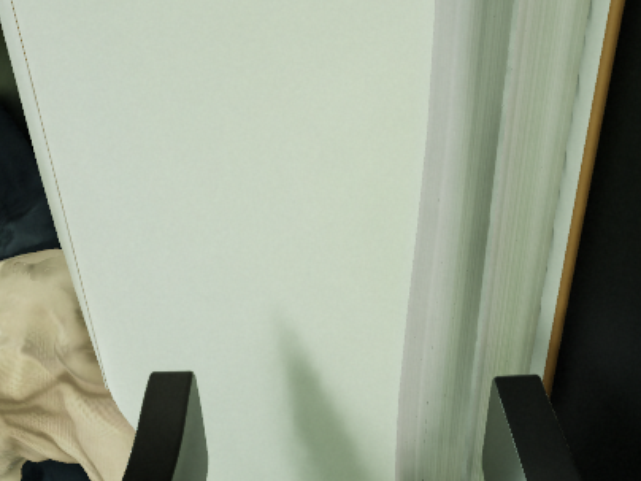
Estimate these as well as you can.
<question>How far back from the lens is the spot at pixel x=589, y=334, in centimetres?</question>
<answer>13.7 cm</answer>
<question>How far should you strafe to line up with the spot at pixel x=589, y=334, in centimetres?</question>
<answer>right: 4.7 cm</answer>
